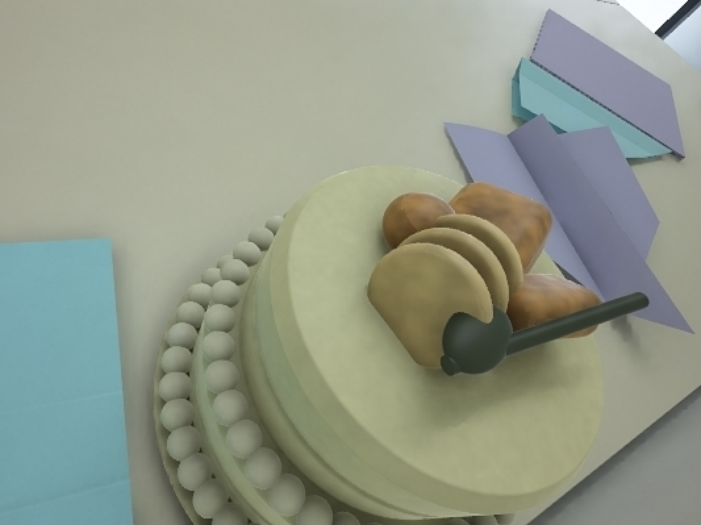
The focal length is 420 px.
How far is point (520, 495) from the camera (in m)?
0.07
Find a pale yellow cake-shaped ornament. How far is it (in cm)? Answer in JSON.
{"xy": [368, 332], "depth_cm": 7.3}
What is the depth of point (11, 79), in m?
0.16
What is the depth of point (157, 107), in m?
0.18
